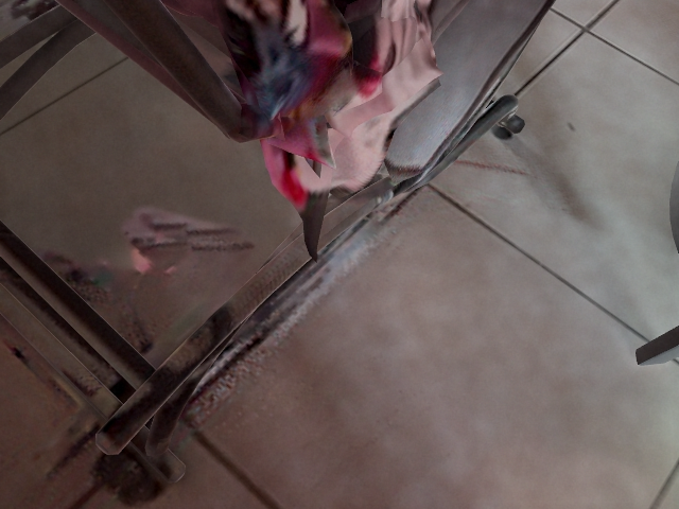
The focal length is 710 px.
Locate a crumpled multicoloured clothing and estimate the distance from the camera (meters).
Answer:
[301,45], 0.395 meters

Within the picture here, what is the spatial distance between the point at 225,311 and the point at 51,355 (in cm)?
26.7

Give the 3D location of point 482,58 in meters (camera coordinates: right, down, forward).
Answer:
(0.122, -0.167, 0.609)

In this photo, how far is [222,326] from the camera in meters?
0.626

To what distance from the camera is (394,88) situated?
472mm

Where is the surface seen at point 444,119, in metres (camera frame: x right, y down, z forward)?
(0.093, -0.120, 0.632)

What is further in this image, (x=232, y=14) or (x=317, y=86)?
(x=317, y=86)

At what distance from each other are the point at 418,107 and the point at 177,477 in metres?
0.442

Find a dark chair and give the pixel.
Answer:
[151,383]

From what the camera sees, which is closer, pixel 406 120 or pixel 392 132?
pixel 392 132

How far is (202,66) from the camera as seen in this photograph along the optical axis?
0.366 metres

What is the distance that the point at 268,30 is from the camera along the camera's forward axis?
1.258 feet

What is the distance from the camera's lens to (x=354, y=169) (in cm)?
52.0

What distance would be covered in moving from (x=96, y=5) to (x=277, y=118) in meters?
0.121

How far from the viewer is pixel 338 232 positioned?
69.1 centimetres

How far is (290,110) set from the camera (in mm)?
447

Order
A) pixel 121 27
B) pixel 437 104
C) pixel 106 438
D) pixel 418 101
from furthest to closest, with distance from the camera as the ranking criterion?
pixel 437 104, pixel 106 438, pixel 418 101, pixel 121 27

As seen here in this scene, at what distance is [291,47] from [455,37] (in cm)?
21.3

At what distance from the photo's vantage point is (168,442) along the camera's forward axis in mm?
727
